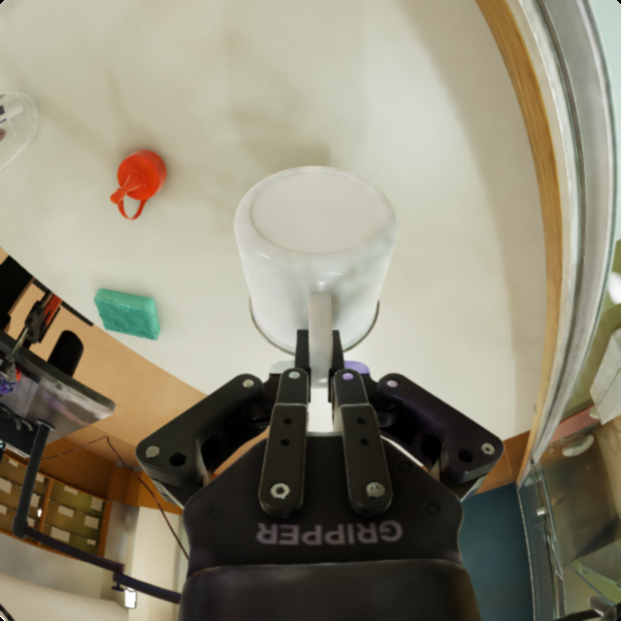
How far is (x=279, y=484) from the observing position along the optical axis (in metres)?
0.073

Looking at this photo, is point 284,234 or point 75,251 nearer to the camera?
point 284,234

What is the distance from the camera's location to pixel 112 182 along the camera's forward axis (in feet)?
0.706

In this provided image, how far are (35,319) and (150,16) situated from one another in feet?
1.407

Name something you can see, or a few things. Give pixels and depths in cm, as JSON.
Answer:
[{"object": "white cup", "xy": [316, 233], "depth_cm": 13.7}, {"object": "green sponge", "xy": [119, 307], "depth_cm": 30.7}, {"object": "red cap", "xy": [139, 166], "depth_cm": 19.3}]

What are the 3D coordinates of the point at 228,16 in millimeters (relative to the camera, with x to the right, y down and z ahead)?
(-55, -199, 128)

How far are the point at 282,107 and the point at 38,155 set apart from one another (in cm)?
24.5

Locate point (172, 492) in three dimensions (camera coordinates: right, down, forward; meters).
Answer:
(-0.045, 0.060, 0.079)

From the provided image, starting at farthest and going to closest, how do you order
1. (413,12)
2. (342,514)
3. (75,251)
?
(75,251), (413,12), (342,514)

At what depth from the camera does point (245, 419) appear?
0.122m

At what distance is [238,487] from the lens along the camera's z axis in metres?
0.077

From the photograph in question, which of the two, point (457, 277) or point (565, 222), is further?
point (457, 277)

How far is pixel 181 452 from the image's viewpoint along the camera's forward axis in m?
0.084

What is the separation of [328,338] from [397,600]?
103 millimetres

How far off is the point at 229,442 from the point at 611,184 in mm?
218

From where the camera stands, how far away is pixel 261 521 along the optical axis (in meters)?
0.067

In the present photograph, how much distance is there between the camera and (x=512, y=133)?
18.2 centimetres

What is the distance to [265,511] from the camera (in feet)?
0.227
